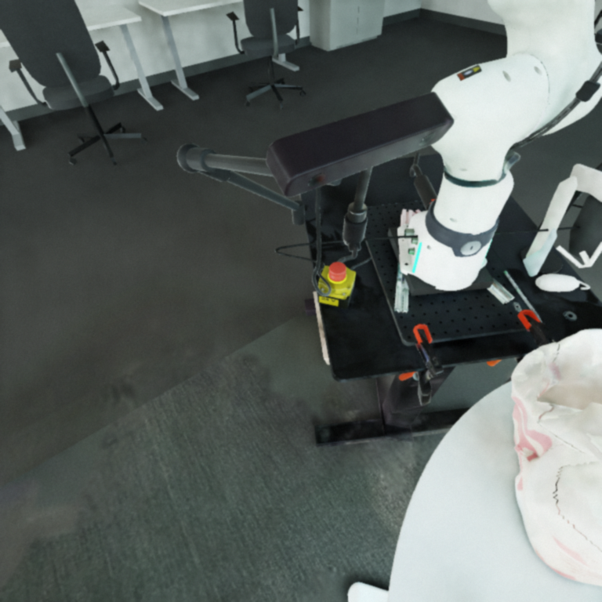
**How far would I have to move to get from the point at (570, 345) to the point at (516, 324) in a straight line (m)? A rough figure will do. Tell me briefly.**
Approximately 0.17 m.

**Please determine how far apart the point at (447, 533) and the point at (499, 75) are. (in m) A rough figure will do. Tell me briefly.**
About 0.62 m.

**Distance from the point at (512, 494) to the point at (351, 230) (m)? A rough figure will do. Tell me briefly.**
I'd say 0.48 m.

**Where along the depth axis is the point at (577, 81), counting from the camera (m)? A rough figure will do. Tell me briefly.**
Its depth is about 0.41 m.

